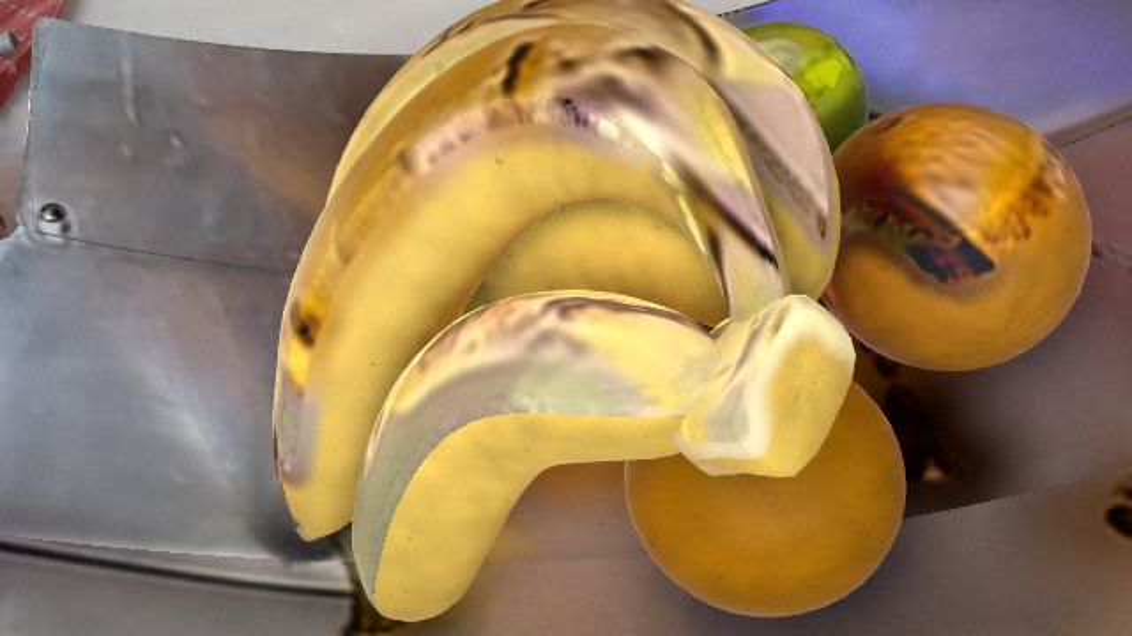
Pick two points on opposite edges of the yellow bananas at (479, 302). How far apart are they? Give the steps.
Actual size ≈ 12.9 cm
Endpoints: (275, 383), (832, 165)
Size in the image = √((832 − 275)² + (383 − 165)²) = 598 px
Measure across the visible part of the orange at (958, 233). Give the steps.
Actual size ≈ 6.5 cm
Endpoints: (948, 370), (969, 102)
Size in the image = √((969 − 948)² + (370 − 102)²) = 269 px
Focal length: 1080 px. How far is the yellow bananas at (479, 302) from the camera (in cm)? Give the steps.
Depth = focal length × actual size ÷ size in the image = 1080 × 12.9 ÷ 598 = 23.3 cm
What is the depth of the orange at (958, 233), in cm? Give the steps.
Depth = focal length × actual size ÷ size in the image = 1080 × 6.5 ÷ 269 = 26.1 cm
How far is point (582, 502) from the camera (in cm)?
29.5
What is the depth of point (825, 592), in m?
0.230
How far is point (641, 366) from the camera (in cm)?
19.1
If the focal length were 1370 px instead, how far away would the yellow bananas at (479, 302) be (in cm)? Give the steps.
Depth = focal length × actual size ÷ size in the image = 1370 × 12.9 ÷ 598 = 29.6 cm
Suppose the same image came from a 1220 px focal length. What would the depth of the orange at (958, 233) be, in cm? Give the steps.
Depth = focal length × actual size ÷ size in the image = 1220 × 6.5 ÷ 269 = 29.5 cm
